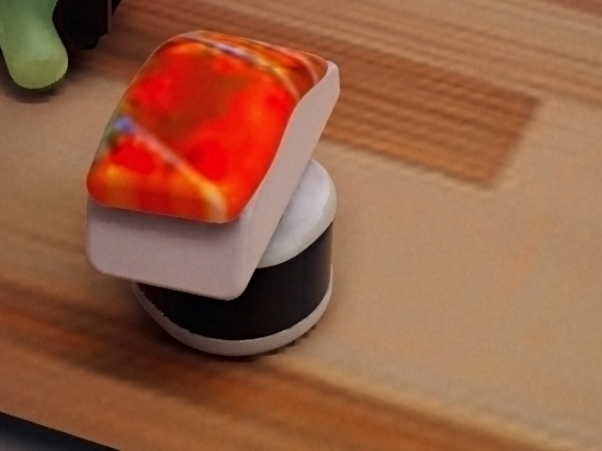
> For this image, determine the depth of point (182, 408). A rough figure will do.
20in
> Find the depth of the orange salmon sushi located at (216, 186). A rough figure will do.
18in
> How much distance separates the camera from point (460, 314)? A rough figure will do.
20in
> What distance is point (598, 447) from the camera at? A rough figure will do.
19in
